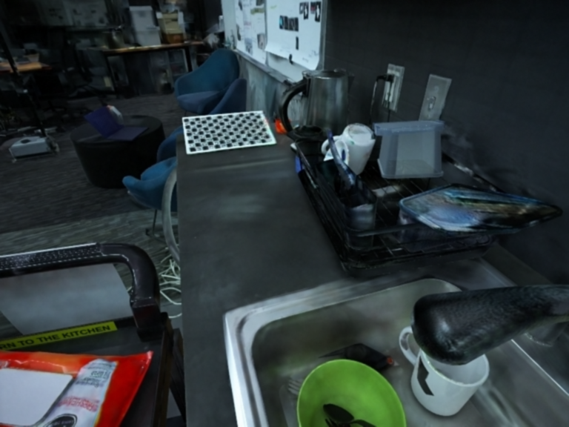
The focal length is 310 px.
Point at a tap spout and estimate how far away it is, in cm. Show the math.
Pixel: (450, 328)
Endpoints: (488, 288), (493, 349)
Size in pixels = sqrt((493 - 488)**2 + (349 - 288)**2) = 61 px
Physical size ~ 5.0 cm
Distance = focal length * physical size / size in pixels = 310 * 5.0 / 61 = 25.4 cm
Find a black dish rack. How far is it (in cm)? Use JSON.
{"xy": [324, 193], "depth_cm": 55.6}
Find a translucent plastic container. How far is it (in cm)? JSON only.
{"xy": [420, 153], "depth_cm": 54.0}
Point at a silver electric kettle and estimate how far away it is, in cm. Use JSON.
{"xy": [330, 98], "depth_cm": 85.4}
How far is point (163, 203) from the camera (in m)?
0.91
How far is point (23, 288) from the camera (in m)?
0.55
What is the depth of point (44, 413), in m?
0.36
